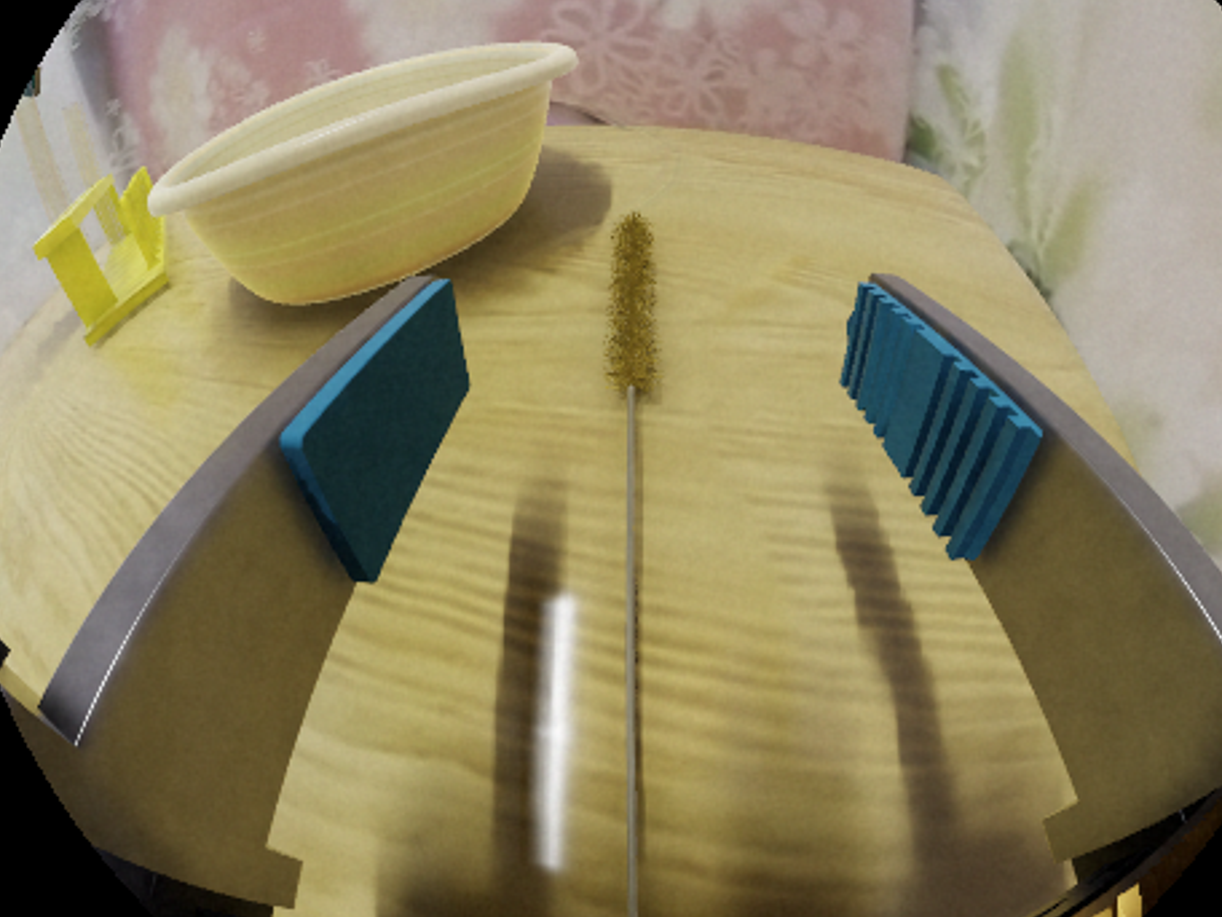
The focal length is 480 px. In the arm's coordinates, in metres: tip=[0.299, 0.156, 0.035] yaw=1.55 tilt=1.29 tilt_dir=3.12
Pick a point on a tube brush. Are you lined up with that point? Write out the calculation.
Tube brush: pixel (631, 248)
Where the gripper would land, going straight down: (651, 494)
Offset right in the picture: about -0.005 m
Offset up in the picture: about 0.111 m
Picture right, in the arm's axes = (cos(yaw), sin(yaw)) = (cos(1.55), sin(1.55)) = (0.021, 1.000)
Picture up, in the arm's axes = (-sin(yaw), cos(yaw)) = (-1.000, 0.021)
Move = offset right * picture right + offset up * picture up = -0.005 * (0.021, 1.000) + 0.111 * (-1.000, 0.021) = (-0.111, -0.003) m
Goal = tip + move = (0.299, 0.156) + (-0.111, -0.003) = (0.188, 0.153) m
Distance to move = sqrt((-0.111)^2 + (-0.003)^2) = 0.111 m
Lined up (within 0.02 m)? 0.111 >= 0.02, so no
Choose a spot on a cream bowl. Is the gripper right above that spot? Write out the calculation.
Cream bowl: pixel (456, 119)
Where the gripper would land, going straight down: (651, 494)
Offset right in the picture: about -0.067 m
Offset up in the picture: about 0.108 m
Picture right, in the arm's axes = (cos(yaw), sin(yaw)) = (cos(1.55), sin(1.55)) = (0.021, 1.000)
Picture up, in the arm's axes = (-sin(yaw), cos(yaw)) = (-1.000, 0.021)
Move = offset right * picture right + offset up * picture up = -0.067 * (0.021, 1.000) + 0.108 * (-1.000, 0.021) = (-0.109, -0.065) m
Goal = tip + move = (0.299, 0.156) + (-0.109, -0.065) = (0.190, 0.091) m
Distance to move = sqrt((-0.109)^2 + (-0.065)^2) = 0.127 m
Lined up (within 0.02 m)? 0.127 >= 0.02, so no
